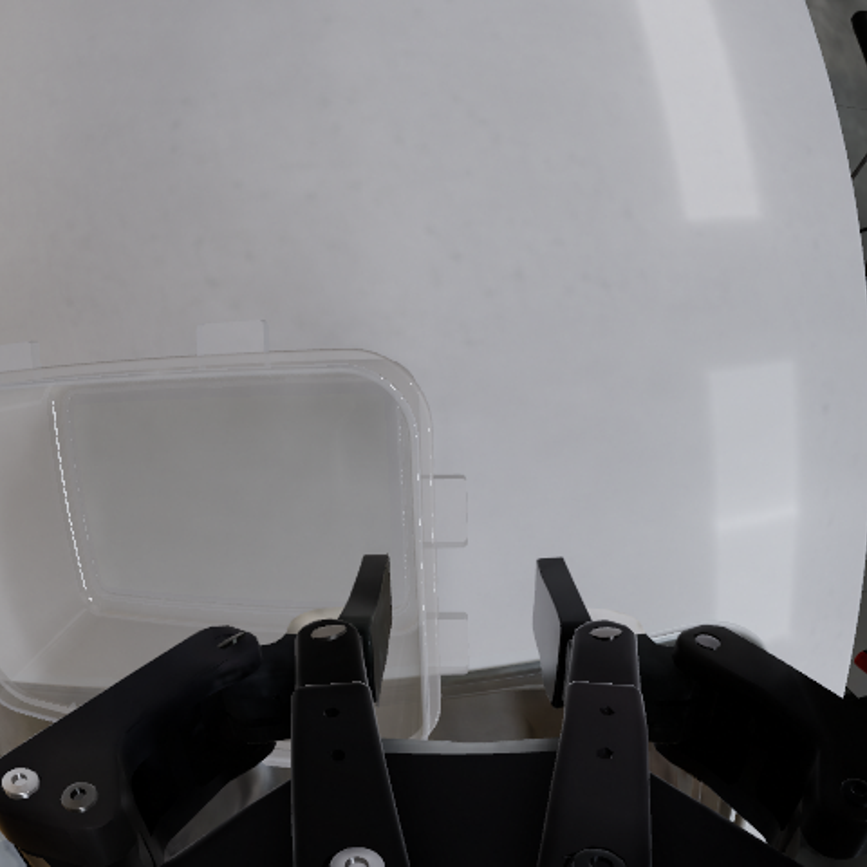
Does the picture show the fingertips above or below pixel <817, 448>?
below
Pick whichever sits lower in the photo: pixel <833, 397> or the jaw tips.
the jaw tips
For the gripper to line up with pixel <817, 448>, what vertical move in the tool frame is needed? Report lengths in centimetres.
up by 2.1
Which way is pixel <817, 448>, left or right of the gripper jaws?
right
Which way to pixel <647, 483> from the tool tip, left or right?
right
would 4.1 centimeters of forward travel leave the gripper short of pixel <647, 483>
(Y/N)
Y
